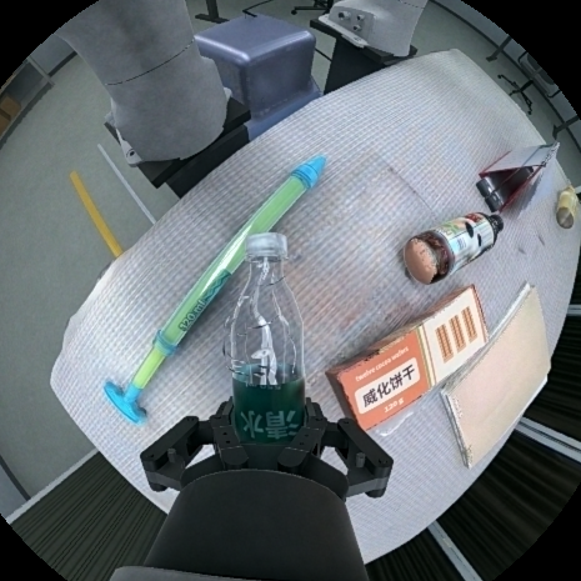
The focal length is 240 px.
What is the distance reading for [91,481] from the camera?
1.777 ft

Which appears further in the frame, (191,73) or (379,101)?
(379,101)

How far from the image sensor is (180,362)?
0.262m

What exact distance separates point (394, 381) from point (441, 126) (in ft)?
1.452

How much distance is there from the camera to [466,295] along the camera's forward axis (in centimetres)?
25.7

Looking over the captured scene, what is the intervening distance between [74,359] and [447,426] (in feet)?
1.912

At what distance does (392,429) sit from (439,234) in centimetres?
25.8

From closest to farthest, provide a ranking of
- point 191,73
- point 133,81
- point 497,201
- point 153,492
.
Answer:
point 133,81 → point 191,73 → point 153,492 → point 497,201

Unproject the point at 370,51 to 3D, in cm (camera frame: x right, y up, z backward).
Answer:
(17.2, 49.6, -30.8)

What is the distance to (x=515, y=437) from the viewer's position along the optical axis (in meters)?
0.493

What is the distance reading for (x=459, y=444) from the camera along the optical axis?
272 millimetres

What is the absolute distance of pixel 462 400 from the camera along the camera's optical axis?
0.873 feet

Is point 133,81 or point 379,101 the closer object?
point 133,81

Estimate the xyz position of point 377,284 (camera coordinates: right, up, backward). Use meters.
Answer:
(0.107, 0.008, -0.284)

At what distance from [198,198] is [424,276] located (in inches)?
11.37

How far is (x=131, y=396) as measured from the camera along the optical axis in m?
0.232

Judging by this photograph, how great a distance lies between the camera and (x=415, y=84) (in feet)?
1.054
